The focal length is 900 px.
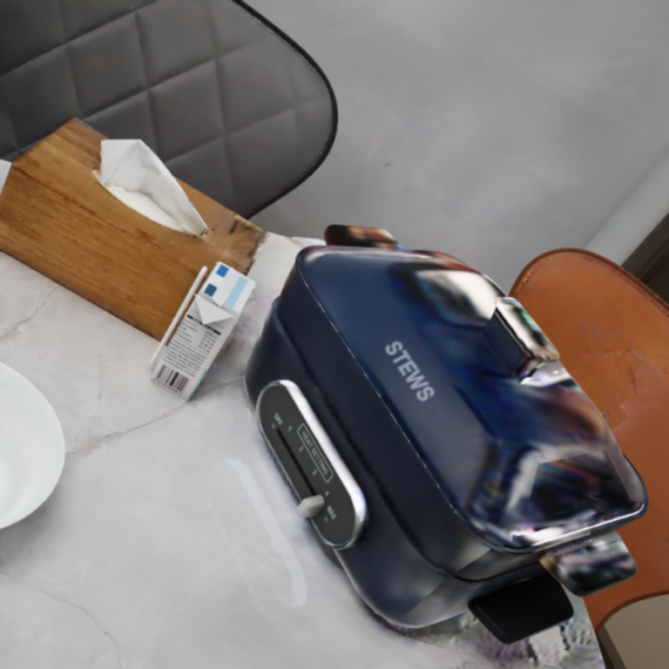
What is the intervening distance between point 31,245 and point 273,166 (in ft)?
1.403

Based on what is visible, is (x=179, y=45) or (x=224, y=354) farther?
(x=179, y=45)

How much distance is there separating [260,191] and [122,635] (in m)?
0.690

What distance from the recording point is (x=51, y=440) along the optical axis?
631 mm

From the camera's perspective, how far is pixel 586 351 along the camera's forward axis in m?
1.170

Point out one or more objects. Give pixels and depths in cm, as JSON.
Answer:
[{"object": "navy cooker", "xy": [529, 426], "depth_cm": 69.6}, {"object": "white tissue", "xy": [158, 186], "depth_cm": 82.5}, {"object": "blue white milk carton", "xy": [185, 350], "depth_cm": 77.0}]

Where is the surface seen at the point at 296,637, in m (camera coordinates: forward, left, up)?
(0.683, 0.029, -0.228)

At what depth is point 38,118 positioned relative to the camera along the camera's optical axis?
1177mm

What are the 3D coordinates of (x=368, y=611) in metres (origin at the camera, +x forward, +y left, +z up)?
(0.735, -0.028, -0.225)

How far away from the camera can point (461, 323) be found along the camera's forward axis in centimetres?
75.6

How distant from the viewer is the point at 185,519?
2.329 feet

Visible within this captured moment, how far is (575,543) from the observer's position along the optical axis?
0.692 m

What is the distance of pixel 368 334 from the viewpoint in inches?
28.39

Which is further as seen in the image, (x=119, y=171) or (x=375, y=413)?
(x=119, y=171)

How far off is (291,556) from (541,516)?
205mm

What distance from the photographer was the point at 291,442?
751 millimetres

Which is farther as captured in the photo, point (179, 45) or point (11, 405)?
point (179, 45)

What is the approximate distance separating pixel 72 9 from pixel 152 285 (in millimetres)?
509
